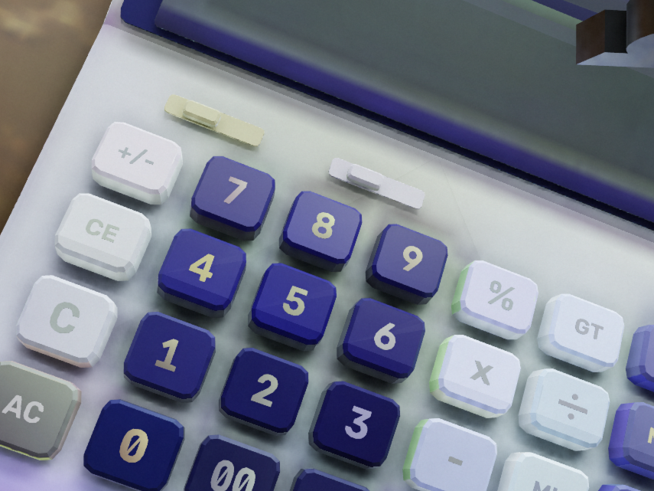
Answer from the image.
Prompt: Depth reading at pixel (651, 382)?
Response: 16.0 centimetres

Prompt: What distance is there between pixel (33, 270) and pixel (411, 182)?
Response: 8.2 centimetres

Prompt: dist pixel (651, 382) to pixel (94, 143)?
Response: 12.9 centimetres

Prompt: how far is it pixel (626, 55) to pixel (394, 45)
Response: 11.1 centimetres

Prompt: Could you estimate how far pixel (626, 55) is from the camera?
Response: 6.1 centimetres

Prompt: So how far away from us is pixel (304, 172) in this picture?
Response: 16.4 centimetres

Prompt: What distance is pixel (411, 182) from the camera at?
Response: 16.8 centimetres

